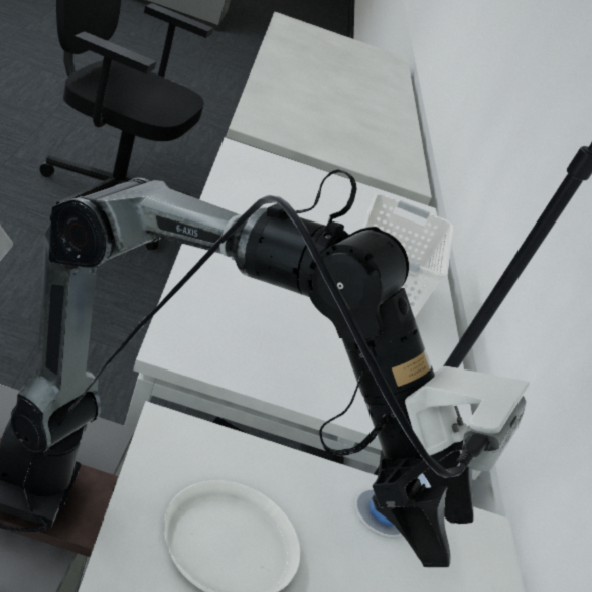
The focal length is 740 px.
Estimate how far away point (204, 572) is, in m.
0.93
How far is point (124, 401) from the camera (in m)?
2.20
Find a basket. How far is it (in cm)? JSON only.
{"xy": [421, 268], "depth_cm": 139.2}
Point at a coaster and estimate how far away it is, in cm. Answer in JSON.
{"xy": [361, 502], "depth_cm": 109.2}
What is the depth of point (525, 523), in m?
1.12
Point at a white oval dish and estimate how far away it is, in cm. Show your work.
Location: (220, 544)
Opposite edges: (181, 491), (280, 590)
Apparent size = sqrt((280 - 181)^2 + (590 - 491)^2) = 140 px
Real size ≈ 18.3 cm
Depth = focal length * real size / apparent size = 740 * 18.3 / 140 = 96.7 cm
